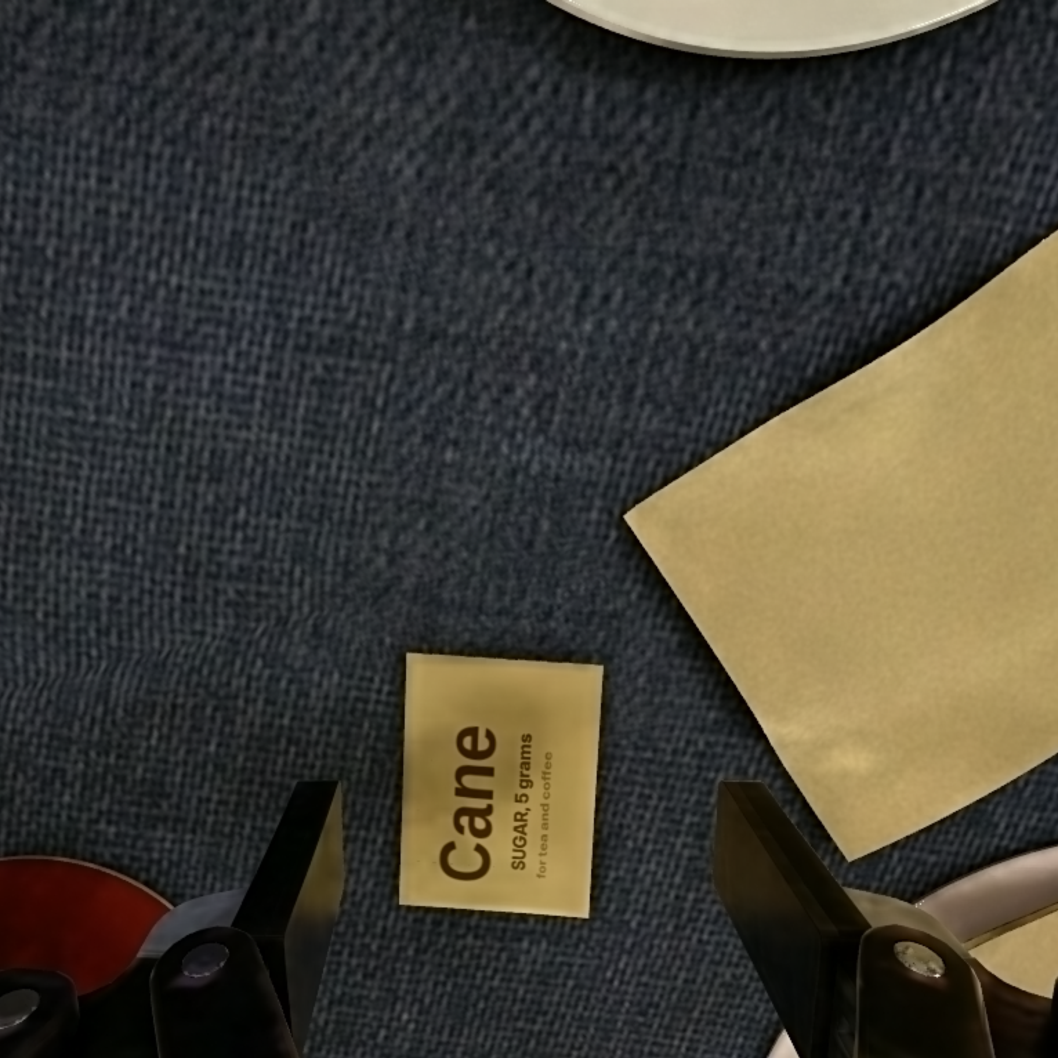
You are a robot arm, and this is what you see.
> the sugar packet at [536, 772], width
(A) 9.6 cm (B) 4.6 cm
B
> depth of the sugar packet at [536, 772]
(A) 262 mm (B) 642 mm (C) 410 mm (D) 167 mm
D
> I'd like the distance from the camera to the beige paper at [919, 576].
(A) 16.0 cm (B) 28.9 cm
A
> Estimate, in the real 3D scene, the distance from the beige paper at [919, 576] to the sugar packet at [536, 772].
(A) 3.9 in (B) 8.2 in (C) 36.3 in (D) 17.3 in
A
